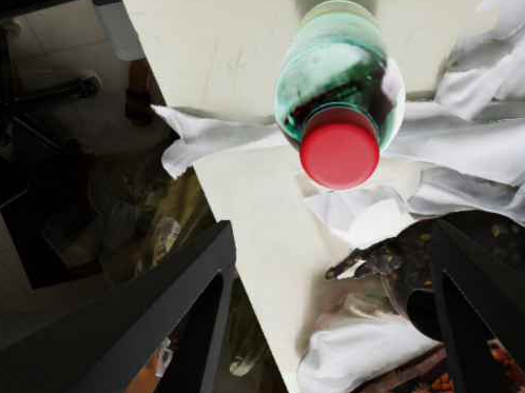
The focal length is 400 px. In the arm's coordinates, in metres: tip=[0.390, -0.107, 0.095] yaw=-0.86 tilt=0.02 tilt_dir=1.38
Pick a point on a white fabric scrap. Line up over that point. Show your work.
White fabric scrap: pixel (337, 211)
Where the gripper would land: (332, 167)
Offset right in the picture ≈ 0.003 m
Offset up in the picture ≈ -0.170 m
Picture right, in the arm's axes = (cos(yaw), sin(yaw)) = (cos(-0.86), sin(-0.86)) = (0.652, -0.758)
Picture up, in the arm's axes = (-sin(yaw), cos(yaw)) = (0.758, 0.652)
Move = offset right · picture right + offset up · picture up = 0.003 · (0.652, -0.758) + (-0.170) · (0.758, 0.652) = (-0.127, -0.113) m
Goal = tip + move = (0.390, -0.107) + (-0.127, -0.113) = (0.263, -0.220) m
Length of the move = √((-0.127)² + (-0.113)²) = 0.170 m
Lined up already (within 0.02 m)? 0.170 ≥ 0.02, so no
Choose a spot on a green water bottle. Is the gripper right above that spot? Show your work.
Green water bottle: pixel (327, 76)
Where the gripper would land: (332, 167)
Offset right in the picture ≈ -0.002 m
Offset up in the picture ≈ 0.027 m
Picture right, in the arm's axes = (cos(yaw), sin(yaw)) = (cos(-0.86), sin(-0.86)) = (0.652, -0.758)
Picture up, in the arm's axes = (-sin(yaw), cos(yaw)) = (0.758, 0.652)
Move = offset right · picture right + offset up · picture up = -0.002 · (0.652, -0.758) + 0.027 · (0.758, 0.652) = (0.019, 0.019) m
Goal = tip + move = (0.390, -0.107) + (0.019, 0.019) = (0.409, -0.088) m
Length of the move = √(0.019² + 0.019²) = 0.027 m
Lined up (within 0.02 m)? 0.027 ≥ 0.02, so no
